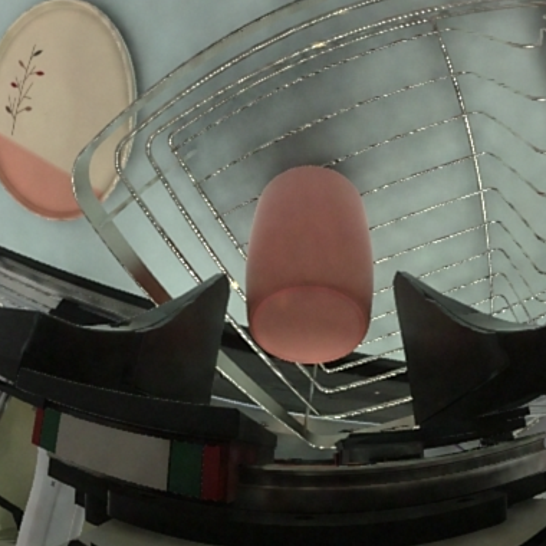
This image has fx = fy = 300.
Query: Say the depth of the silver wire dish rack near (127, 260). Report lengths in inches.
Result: The camera is 5.8 inches from the silver wire dish rack near (127, 260).
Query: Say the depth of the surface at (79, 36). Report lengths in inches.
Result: The camera is 6.1 inches from the surface at (79, 36).
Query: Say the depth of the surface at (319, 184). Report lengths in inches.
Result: The camera is 6.5 inches from the surface at (319, 184).
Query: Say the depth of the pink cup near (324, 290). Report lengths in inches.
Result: The camera is 4.5 inches from the pink cup near (324, 290).
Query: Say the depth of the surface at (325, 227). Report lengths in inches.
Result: The camera is 5.3 inches from the surface at (325, 227).
